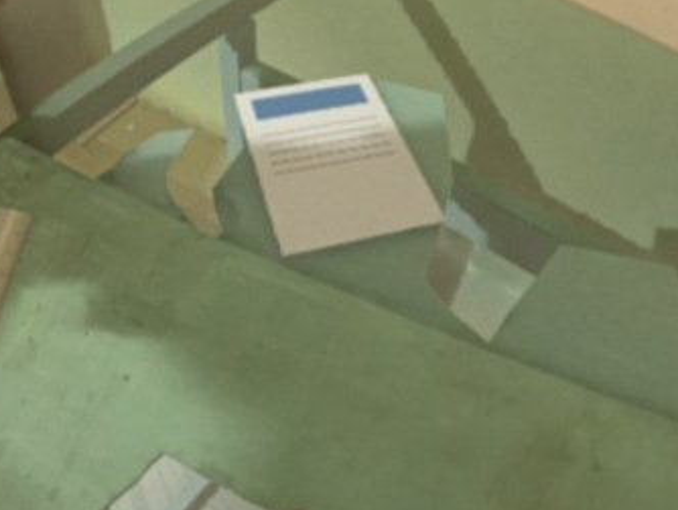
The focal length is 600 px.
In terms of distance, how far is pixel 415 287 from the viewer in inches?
9.05

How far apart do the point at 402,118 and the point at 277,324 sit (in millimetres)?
127

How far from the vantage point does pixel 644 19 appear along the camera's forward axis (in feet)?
1.203

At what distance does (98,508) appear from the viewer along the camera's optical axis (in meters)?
0.170

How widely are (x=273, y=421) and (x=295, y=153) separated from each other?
12.3cm

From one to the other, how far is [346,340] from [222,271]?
5.4 cm

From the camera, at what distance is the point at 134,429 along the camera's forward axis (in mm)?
187

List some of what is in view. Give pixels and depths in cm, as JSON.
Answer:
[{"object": "white printed paper", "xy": [317, 187], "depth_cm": 25.3}]

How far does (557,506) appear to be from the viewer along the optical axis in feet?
0.589

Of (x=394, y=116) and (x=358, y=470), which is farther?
(x=394, y=116)

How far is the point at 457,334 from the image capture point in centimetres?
21.9

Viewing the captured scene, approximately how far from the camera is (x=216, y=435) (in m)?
0.188

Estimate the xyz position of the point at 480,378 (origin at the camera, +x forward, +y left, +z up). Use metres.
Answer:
(0.206, -0.050, -0.044)

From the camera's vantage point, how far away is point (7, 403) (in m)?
0.186

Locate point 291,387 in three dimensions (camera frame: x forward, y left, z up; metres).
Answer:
(0.200, 0.016, -0.045)

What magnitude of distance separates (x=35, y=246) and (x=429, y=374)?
6.43 inches
